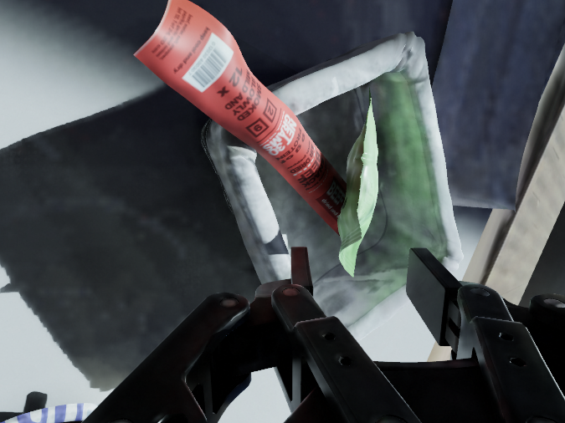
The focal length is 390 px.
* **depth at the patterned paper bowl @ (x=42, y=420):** 23.8 centimeters
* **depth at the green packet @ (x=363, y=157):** 23.4 centimeters
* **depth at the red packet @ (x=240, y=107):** 17.1 centimeters
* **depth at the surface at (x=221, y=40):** 15.4 centimeters
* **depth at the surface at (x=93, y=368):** 28.2 centimeters
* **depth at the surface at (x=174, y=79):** 14.9 centimeters
